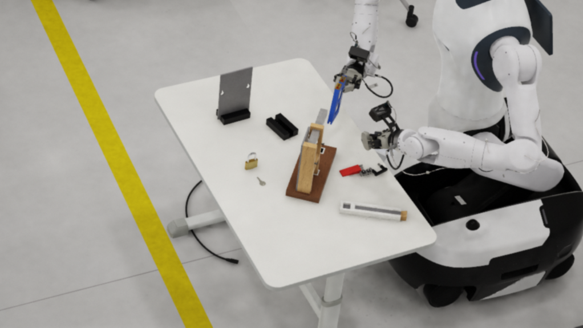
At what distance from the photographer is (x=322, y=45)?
5.975m

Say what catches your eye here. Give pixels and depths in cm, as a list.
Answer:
- wooden structure (306, 177): 429.2 cm
- chair (412, 23): 611.3 cm
- grey panel (237, 100): 457.7 cm
- door (334, 110): 443.7 cm

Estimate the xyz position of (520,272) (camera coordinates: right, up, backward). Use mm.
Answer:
(811, -384, -4815)

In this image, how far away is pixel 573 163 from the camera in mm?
5540

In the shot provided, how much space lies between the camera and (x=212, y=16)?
6.061 metres

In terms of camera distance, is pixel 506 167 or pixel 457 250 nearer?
pixel 506 167

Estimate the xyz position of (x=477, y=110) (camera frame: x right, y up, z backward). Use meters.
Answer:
(0.609, 0.176, -4.456)

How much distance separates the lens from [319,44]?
235.39 inches

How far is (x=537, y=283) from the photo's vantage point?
4.935 meters

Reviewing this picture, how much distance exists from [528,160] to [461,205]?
0.838 metres

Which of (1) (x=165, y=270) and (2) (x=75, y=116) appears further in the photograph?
(2) (x=75, y=116)

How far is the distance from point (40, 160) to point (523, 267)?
1.896m

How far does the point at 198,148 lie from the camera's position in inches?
176.64

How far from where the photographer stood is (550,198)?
4836mm

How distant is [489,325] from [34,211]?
5.650ft

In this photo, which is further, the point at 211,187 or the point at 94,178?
the point at 94,178

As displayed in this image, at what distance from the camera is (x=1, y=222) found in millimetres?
5005

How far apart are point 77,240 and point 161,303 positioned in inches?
17.02
